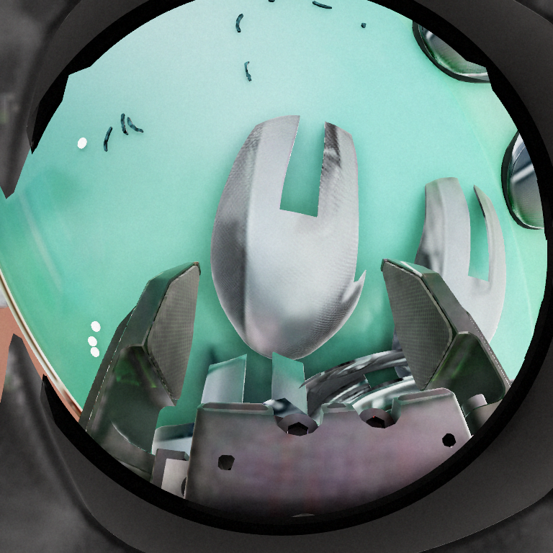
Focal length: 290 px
the grey mouse shell at column 270, row 248 vs the spot at pixel column 435, row 383 closest: the spot at pixel column 435, row 383
viewer distance to the spot at pixel column 54, row 483: 0.011 metres
the spot at pixel column 482, row 503 depth: 0.011 metres
true distance the grey mouse shell at column 270, row 248 to the spot at pixel column 311, row 265: 0.016 metres
